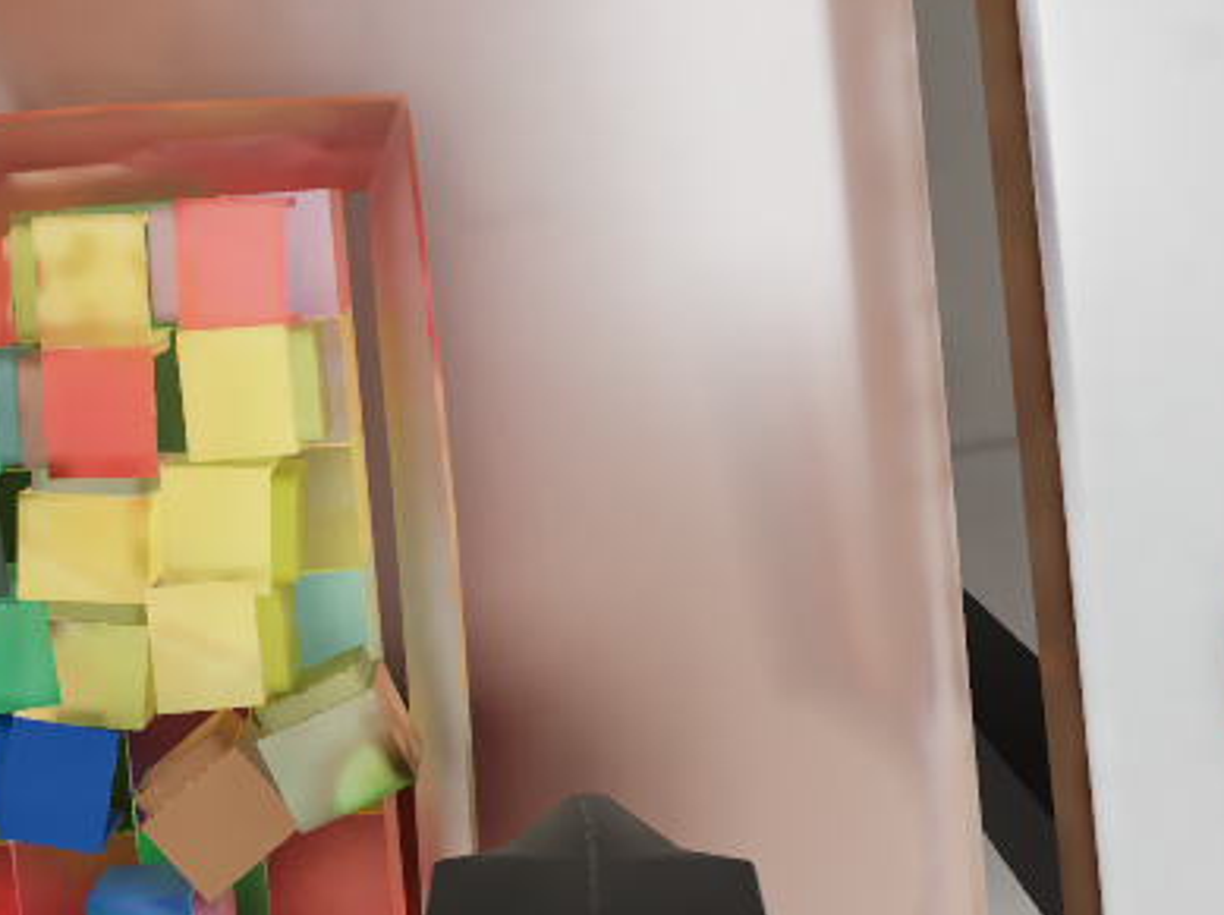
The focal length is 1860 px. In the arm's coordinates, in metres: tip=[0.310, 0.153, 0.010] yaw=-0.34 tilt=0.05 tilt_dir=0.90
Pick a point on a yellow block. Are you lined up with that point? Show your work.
Yellow block: pixel (250, 532)
Where the gripper would land: (571, 628)
Error right in the image ≈ -0.039 m
Error up in the image ≈ 0.019 m
Image right, in the arm's axes = (cos(yaw), sin(yaw)) = (cos(-0.34), sin(-0.34)) = (0.943, -0.333)
Image up, in the arm's axes = (-sin(yaw), cos(yaw)) = (0.333, 0.943)
Move = error right × image right + error up × image up = -0.039 × (0.943, -0.333) + 0.019 × (0.333, 0.943) = (-0.030, 0.031) m
New position = tip + move = (0.310, 0.153) + (-0.030, 0.031) = (0.280, 0.184) m
Distance to move = √((-0.030)² + 0.031²) = 0.043 m
Lined up (within 0.02 m)? 0.043 ≥ 0.02, so no
